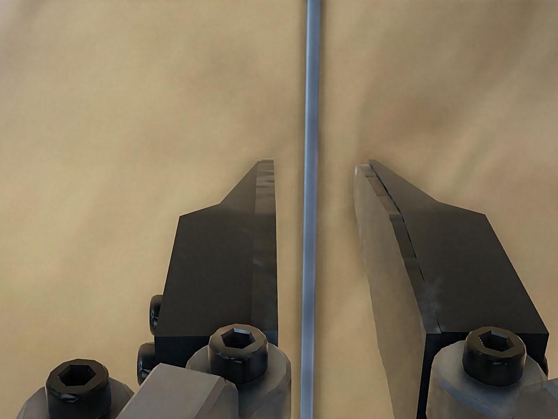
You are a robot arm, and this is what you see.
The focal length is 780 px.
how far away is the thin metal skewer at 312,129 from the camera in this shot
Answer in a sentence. Measured from the camera, the thin metal skewer at 312,129 is 14.2 centimetres away.
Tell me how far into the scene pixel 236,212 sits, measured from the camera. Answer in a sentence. Pixel 236,212 is at a depth of 10.1 centimetres.
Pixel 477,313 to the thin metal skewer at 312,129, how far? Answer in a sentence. A string stretched from pixel 477,313 to the thin metal skewer at 312,129 would measure 6.8 centimetres.
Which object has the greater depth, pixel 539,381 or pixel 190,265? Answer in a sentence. Depth comparison of pixel 539,381 and pixel 190,265: the farther is pixel 190,265.
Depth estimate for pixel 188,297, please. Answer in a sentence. Pixel 188,297 sits 8.3 centimetres from the camera.
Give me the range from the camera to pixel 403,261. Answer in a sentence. The scene depth at pixel 403,261 is 9.0 centimetres.
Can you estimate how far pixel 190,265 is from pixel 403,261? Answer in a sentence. The segment joining pixel 403,261 and pixel 190,265 has a length of 2.5 centimetres.
